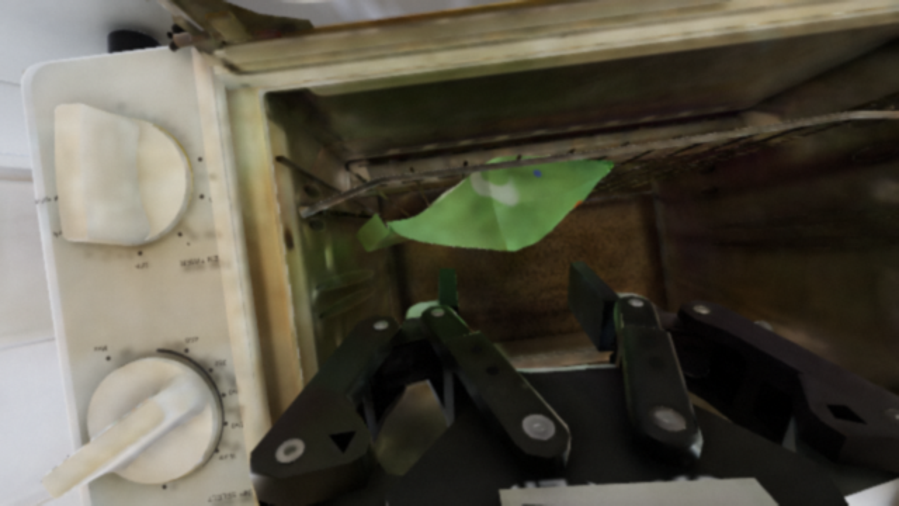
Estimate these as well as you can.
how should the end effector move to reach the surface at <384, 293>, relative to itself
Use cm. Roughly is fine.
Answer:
8 cm to the left / 6 cm down / 12 cm forward
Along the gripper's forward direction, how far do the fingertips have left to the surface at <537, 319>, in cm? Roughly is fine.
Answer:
14 cm
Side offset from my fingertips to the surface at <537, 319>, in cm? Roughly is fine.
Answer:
6 cm to the right
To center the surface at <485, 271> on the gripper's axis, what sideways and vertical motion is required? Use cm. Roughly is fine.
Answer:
1 cm to the right / 6 cm down
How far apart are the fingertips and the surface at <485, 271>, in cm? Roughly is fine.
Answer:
17 cm
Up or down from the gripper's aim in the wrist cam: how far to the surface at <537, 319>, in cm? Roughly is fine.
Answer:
10 cm down
